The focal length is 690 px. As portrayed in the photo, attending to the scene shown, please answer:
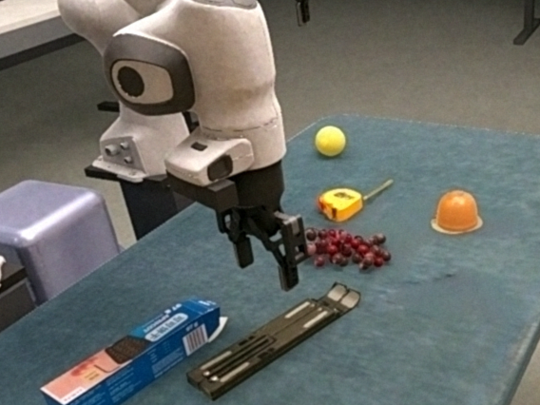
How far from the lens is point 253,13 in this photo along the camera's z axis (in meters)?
0.71

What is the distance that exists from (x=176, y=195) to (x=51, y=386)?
2.137 feet

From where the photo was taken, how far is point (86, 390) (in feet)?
2.71

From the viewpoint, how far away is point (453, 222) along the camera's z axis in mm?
1102

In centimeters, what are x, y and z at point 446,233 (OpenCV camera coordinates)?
(29.3, 5.1, 110.9)

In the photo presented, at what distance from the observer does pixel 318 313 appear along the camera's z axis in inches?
37.02

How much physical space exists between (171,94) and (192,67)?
35 mm

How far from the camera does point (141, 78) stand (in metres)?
0.74

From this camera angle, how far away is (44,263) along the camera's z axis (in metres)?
1.29

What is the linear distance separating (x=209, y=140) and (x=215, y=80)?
0.226ft

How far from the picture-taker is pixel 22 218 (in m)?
1.32

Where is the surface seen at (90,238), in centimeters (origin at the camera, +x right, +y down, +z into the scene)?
(-32.9, 7.2, 137.7)

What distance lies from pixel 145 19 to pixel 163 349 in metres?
0.40

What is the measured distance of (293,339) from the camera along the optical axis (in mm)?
900

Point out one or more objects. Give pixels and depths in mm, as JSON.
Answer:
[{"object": "orange jelly cup", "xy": [460, 210], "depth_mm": 1093}, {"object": "yellow tape measure", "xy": [333, 206], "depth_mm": 1202}, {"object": "folded laptop stand", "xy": [326, 308], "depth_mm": 947}, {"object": "biscuit box", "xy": [90, 398], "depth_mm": 833}]
